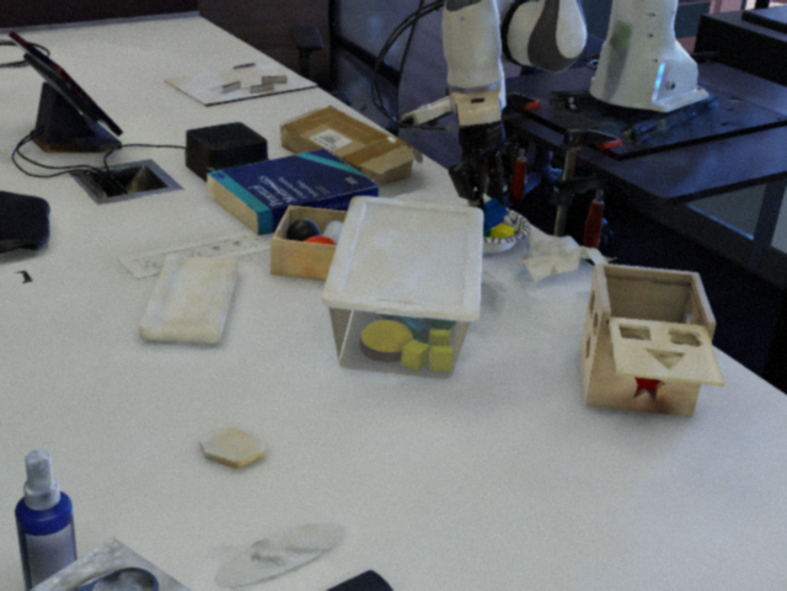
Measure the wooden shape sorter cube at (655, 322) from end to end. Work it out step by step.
True span ≈ 19.8 cm
Edges: (647, 412), (661, 268)
Span in pixels = √((661 - 647)² + (412 - 268)²) = 145 px
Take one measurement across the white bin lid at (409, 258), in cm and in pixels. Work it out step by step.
True span ≈ 20.5 cm
Edges: (335, 251), (481, 265)
Span in pixels = √((481 - 335)² + (265 - 251)²) = 147 px
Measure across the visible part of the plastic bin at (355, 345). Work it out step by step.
True span ≈ 16.8 cm
Edges: (334, 337), (460, 350)
Span in pixels = √((460 - 334)² + (350 - 337)²) = 127 px
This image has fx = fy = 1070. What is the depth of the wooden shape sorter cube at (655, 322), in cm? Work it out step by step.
Depth = focal length · true span / span in pixels = 1070 · 19.8 / 145 = 146.1 cm
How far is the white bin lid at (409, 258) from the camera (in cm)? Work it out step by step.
Depth = focal length · true span / span in pixels = 1070 · 20.5 / 147 = 149.2 cm
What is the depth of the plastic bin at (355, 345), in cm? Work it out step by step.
Depth = focal length · true span / span in pixels = 1070 · 16.8 / 127 = 141.5 cm
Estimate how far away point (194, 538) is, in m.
1.15
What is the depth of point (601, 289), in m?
1.40
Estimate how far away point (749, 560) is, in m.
1.18
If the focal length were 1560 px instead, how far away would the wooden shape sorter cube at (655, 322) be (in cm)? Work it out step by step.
Depth = focal length · true span / span in pixels = 1560 · 19.8 / 145 = 213.0 cm
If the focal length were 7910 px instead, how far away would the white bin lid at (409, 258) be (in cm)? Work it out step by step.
Depth = focal length · true span / span in pixels = 7910 · 20.5 / 147 = 1103.1 cm
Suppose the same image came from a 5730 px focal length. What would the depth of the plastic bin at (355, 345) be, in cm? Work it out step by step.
Depth = focal length · true span / span in pixels = 5730 · 16.8 / 127 = 758.0 cm
